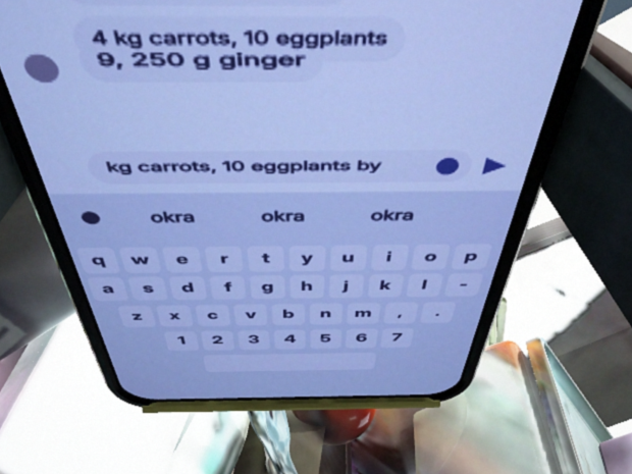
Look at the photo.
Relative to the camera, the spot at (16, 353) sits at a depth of 38.1 centimetres.
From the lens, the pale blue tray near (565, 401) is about 46.1 centimetres away.
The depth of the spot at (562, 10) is 7.8 centimetres.
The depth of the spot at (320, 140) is 9.0 centimetres.
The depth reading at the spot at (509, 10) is 7.7 centimetres.
